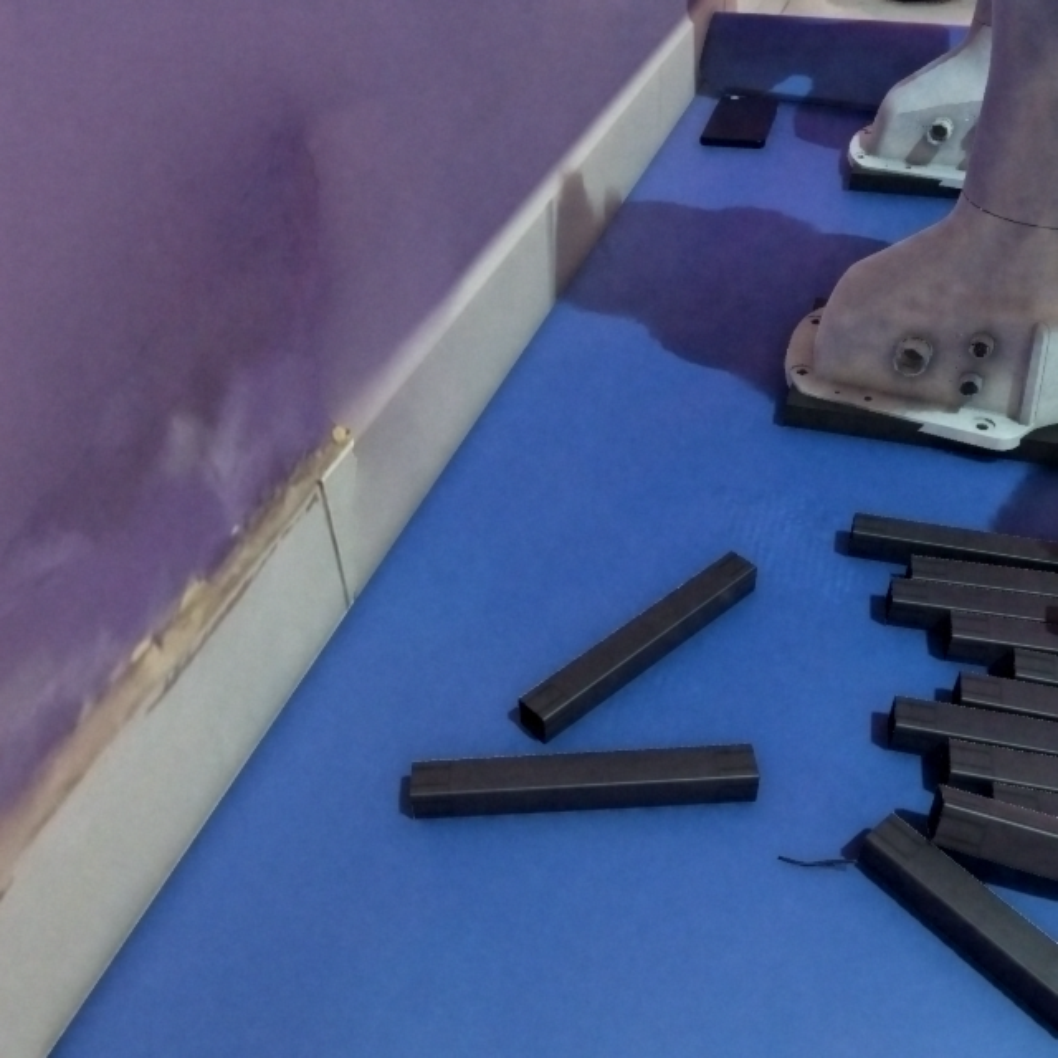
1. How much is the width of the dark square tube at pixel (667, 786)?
2.8 cm.
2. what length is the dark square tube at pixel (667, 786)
16.8 cm.
